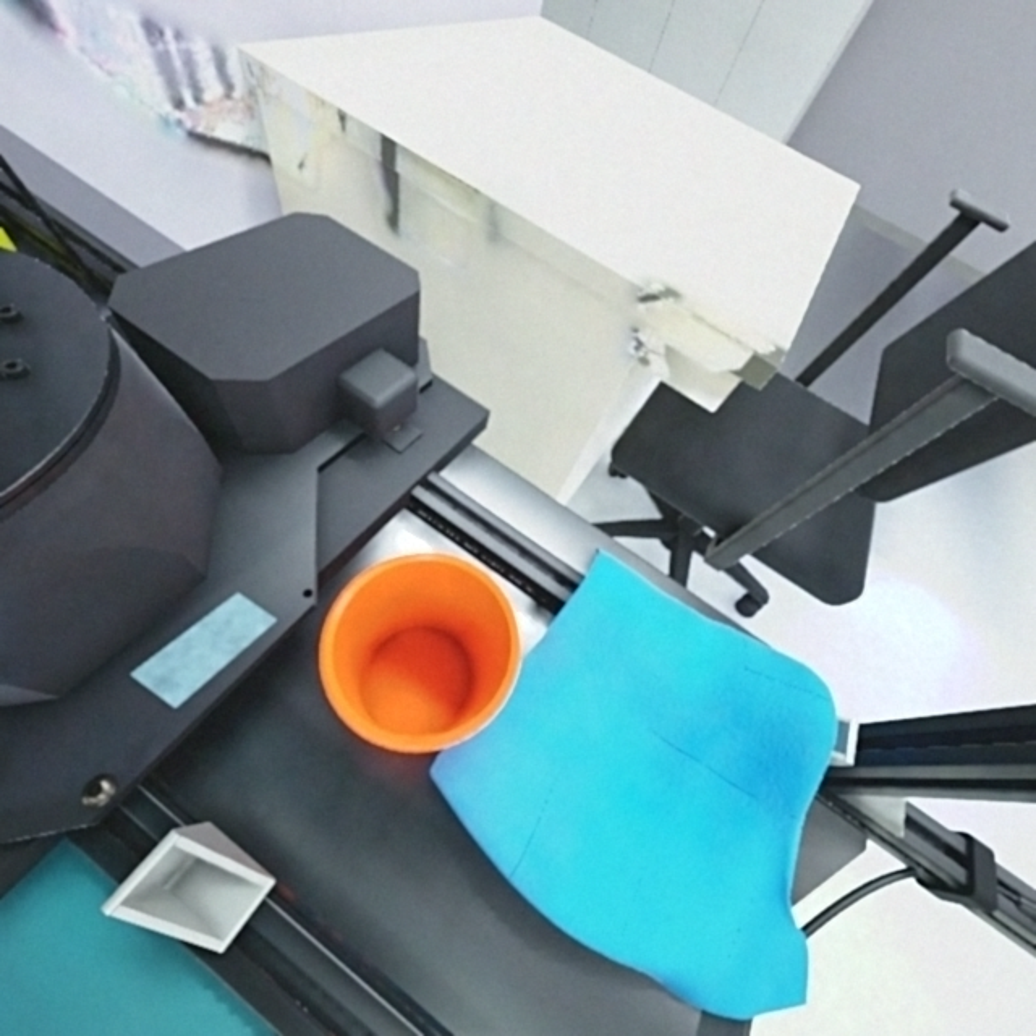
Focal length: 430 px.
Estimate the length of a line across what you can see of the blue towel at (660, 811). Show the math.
True span ≈ 12.9 cm
Opposite edges: (586, 945), (755, 641)
Span in pixels = √((755 − 586)² + (945 − 641)²) = 348 px
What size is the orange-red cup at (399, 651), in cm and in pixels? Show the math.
True span ≈ 6.2 cm
Opposite edges: (320, 651), (520, 651)
Span in pixels = 520 − 320 = 200 px
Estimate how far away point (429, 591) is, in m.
0.175
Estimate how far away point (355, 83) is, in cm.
52.5
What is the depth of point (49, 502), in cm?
10.6
